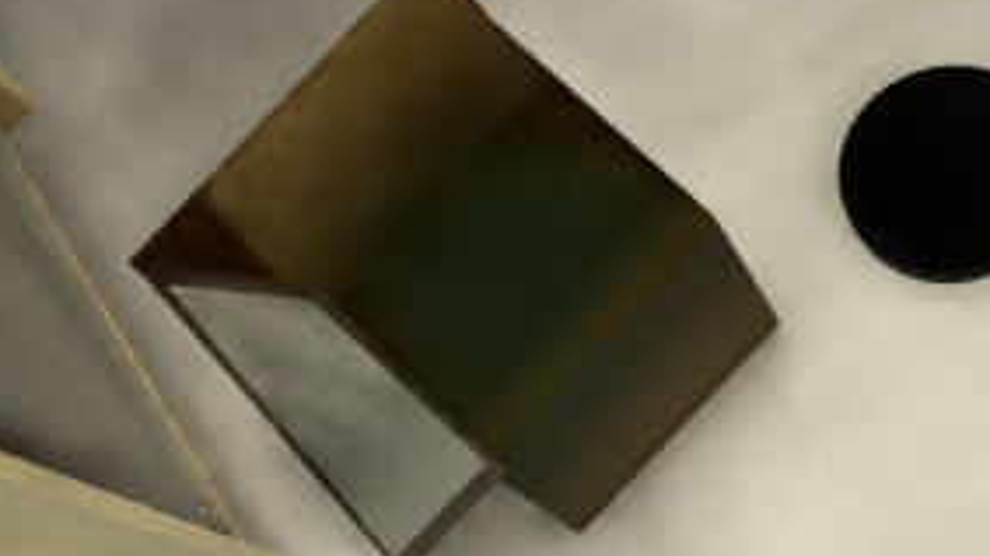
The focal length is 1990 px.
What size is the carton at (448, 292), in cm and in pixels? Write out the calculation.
Real span ~ 19.6 cm
Endpoints: (265, 119), (637, 471)
Span in pixels = sqrt((637 - 265)**2 + (471 - 119)**2) = 512 px
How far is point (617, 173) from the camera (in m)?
0.68
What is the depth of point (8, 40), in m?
0.93
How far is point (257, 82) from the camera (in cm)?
88.6
